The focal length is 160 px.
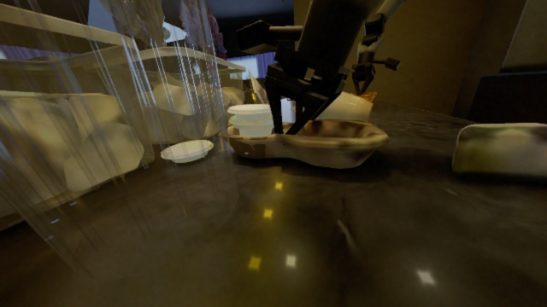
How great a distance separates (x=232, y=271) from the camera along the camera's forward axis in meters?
0.091

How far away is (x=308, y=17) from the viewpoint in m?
0.160

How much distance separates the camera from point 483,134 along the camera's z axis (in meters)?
0.135

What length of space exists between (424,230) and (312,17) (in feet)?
0.647

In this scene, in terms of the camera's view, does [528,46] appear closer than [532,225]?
No

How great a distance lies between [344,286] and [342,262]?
1.2 centimetres

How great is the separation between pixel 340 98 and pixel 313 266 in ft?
1.091

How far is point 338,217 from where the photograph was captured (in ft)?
0.395

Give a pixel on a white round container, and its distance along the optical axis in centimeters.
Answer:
[247,123], 21.8 centimeters

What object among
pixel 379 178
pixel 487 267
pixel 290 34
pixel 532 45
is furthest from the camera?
pixel 532 45

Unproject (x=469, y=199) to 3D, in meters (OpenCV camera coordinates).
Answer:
(0.151, 0.036, 0.125)

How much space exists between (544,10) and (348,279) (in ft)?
2.318

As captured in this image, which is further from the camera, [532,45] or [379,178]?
[532,45]

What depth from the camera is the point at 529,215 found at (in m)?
0.107

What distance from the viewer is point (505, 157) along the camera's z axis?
0.133 m

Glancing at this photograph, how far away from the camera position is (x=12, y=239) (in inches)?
5.10

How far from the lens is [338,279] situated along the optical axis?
0.082 metres

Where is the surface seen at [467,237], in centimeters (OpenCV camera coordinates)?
(11.6, 5.0, 9.7)
